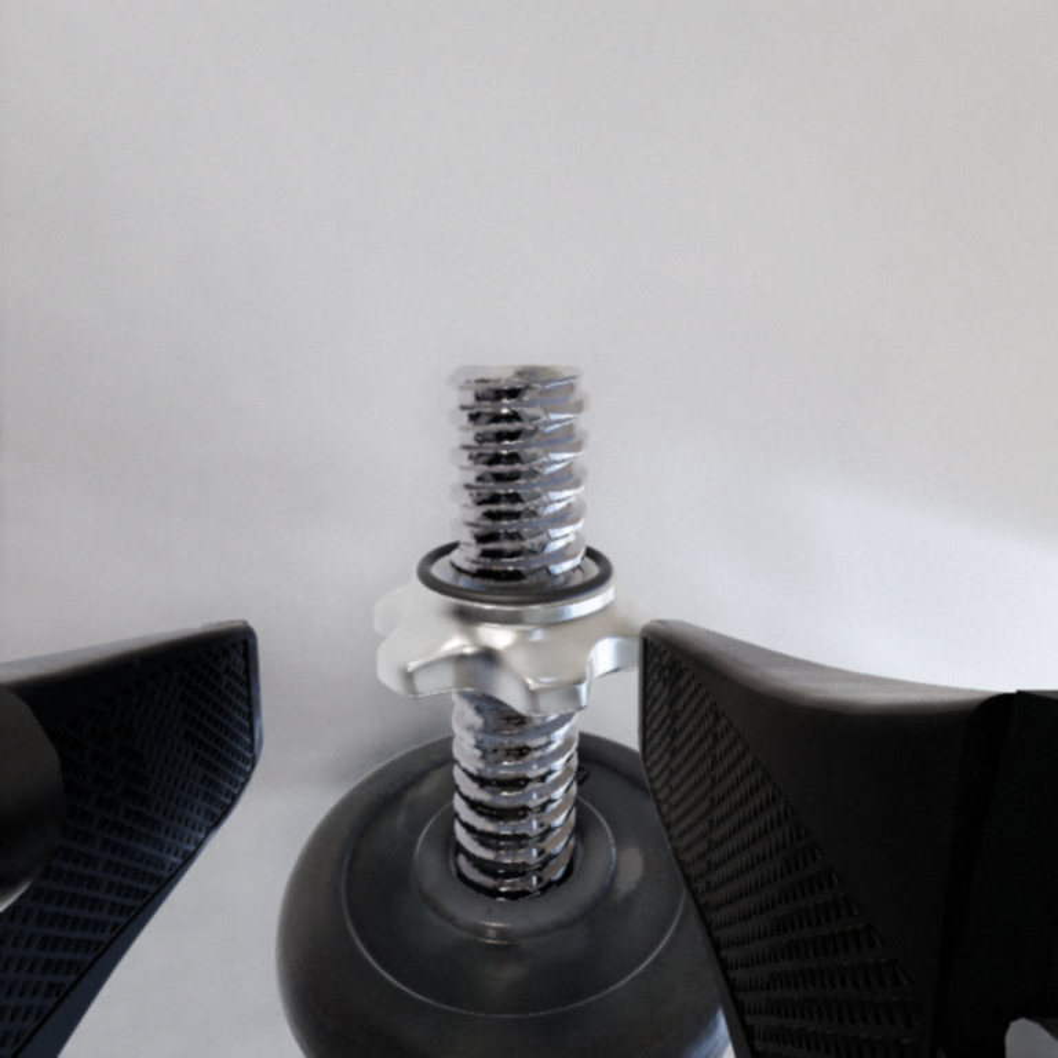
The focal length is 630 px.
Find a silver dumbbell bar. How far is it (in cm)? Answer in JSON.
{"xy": [526, 411], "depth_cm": 9.5}
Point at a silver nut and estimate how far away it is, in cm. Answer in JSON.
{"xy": [426, 617], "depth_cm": 10.3}
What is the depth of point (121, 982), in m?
0.153
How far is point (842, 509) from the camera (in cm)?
21.0
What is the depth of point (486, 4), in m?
0.132
